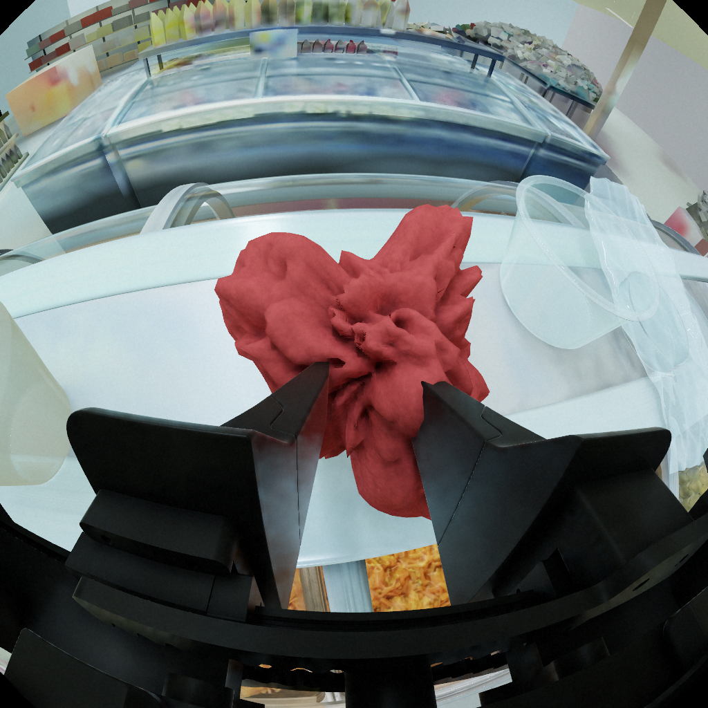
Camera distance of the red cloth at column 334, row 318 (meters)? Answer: 0.102 metres.
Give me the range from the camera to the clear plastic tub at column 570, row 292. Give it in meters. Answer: 0.175 metres.
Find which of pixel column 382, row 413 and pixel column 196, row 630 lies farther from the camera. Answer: Pixel column 382, row 413.
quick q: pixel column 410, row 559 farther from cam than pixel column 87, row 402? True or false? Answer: True.
